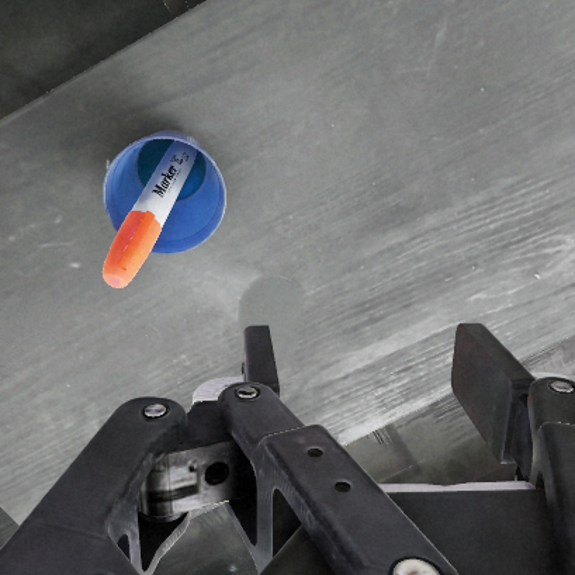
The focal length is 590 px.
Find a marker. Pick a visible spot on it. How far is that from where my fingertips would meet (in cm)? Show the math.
Where the fingertips would meet: at (361, 349), depth ≈ 17.3 cm
Marker: at (168, 169), depth ≈ 39.4 cm
Ahead = object depth - fingertip depth = 39.4 - 17.3 = 22.1 cm
Right of the fingertips ≈ -9.5 cm
Down from the fingertips ≈ -9.5 cm
Distance = sqrt(ahead^2 + right^2 + down^2) = sqrt(22.1^2 + (-9.5)^2 + (-9.5)^2) = 25.9 cm
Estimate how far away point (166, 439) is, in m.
0.109
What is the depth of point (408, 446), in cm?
156.0
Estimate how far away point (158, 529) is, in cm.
11.7
